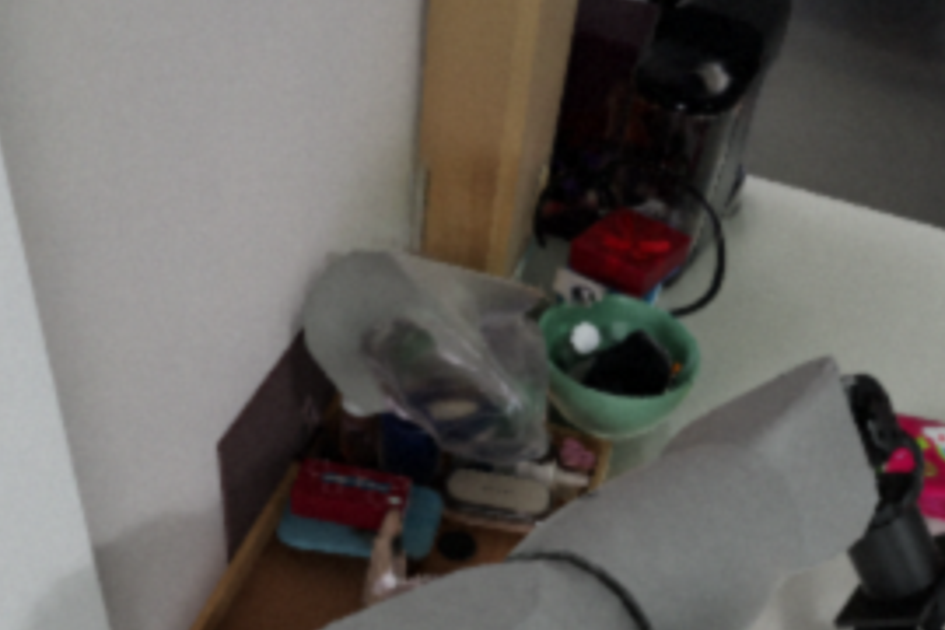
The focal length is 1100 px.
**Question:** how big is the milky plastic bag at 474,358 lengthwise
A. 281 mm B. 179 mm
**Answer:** B. 179 mm

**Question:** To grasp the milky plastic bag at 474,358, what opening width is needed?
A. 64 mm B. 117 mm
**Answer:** B. 117 mm

